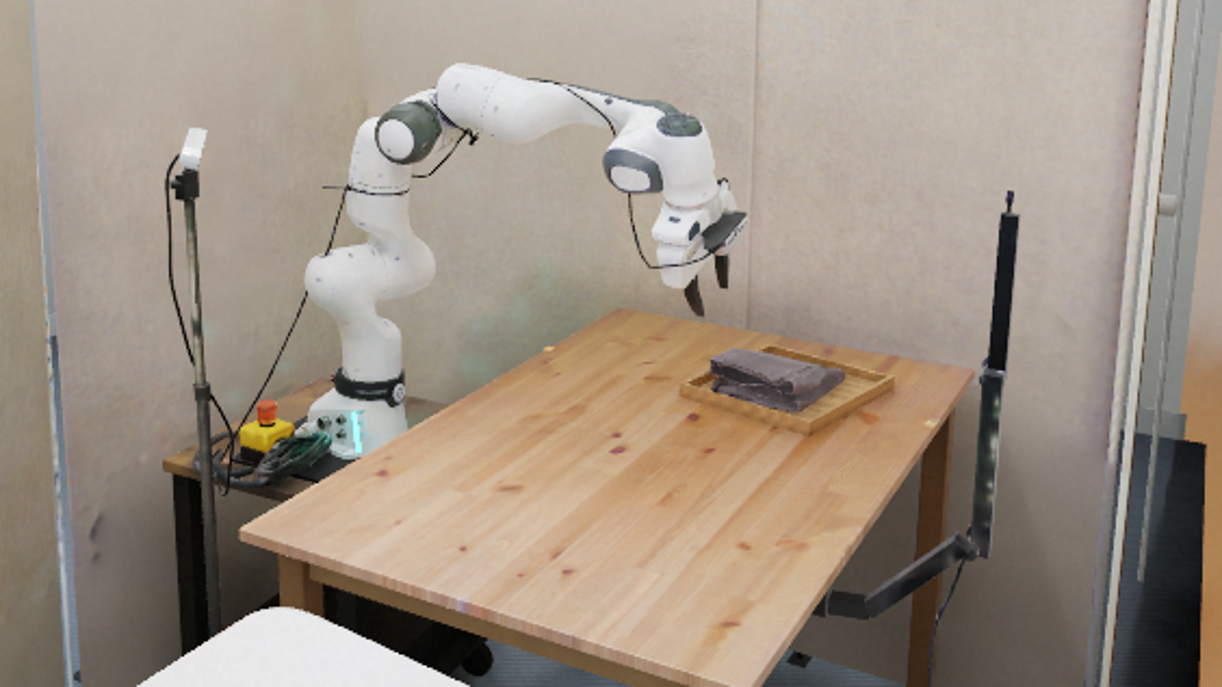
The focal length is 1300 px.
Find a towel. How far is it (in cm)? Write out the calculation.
Position in the image: (809, 386)
Opposite edges: (710, 367), (827, 393)
Size in the image = sqrt((827 - 710)**2 + (393 - 367)**2) = 120 px
Real size ~ 20.5 cm
Depth = focal length * real size / size in the image = 1300 * 20.5 / 120 = 222.1 cm
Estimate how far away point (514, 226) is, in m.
2.886
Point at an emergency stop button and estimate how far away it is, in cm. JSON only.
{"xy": [252, 441], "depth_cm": 236.4}
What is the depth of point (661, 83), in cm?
268.1
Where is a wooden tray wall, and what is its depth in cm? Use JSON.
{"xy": [705, 393], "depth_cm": 223.9}
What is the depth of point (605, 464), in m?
1.998
